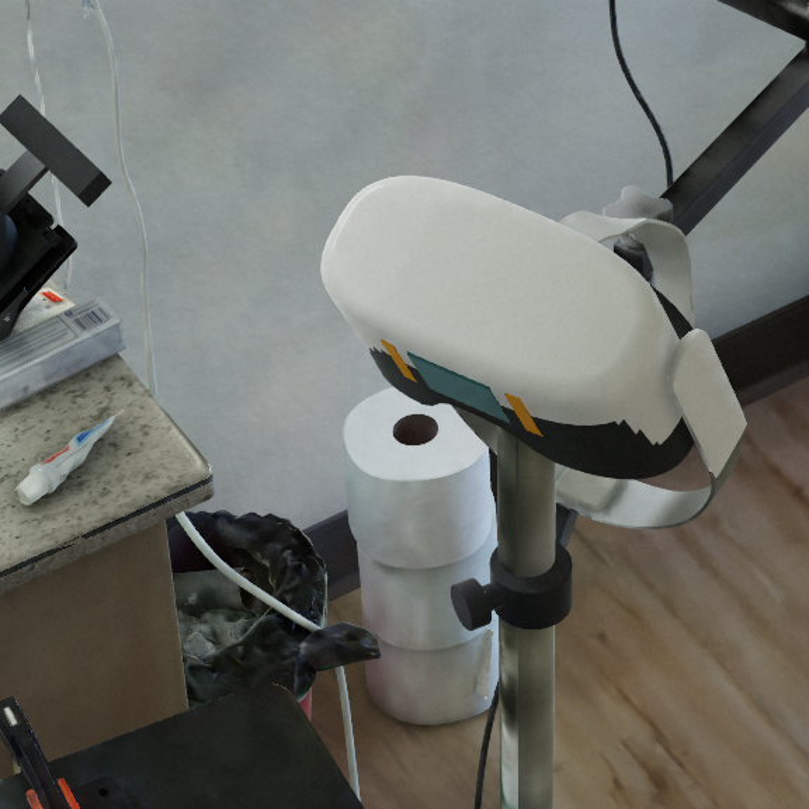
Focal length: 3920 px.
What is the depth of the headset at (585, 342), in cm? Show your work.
Actual size ≈ 23.6 cm
Edges: (365, 186), (739, 451)
Size in the image = √((739 - 365)² + (451 - 186)²) = 458 px
Distance = focal length · actual size / size in the image = 3920 · 23.6 / 458 = 202.0 cm
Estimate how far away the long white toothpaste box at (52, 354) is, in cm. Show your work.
Actual size ≈ 4.6 cm
Edges: (36, 323), (64, 378)
Size in the image = √((64 - 36)² + (378 - 323)²) = 62 px
Distance = focal length · actual size / size in the image = 3920 · 4.6 / 62 = 290.8 cm
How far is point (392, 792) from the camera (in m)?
3.695
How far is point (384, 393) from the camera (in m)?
3.587
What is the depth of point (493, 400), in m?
1.900
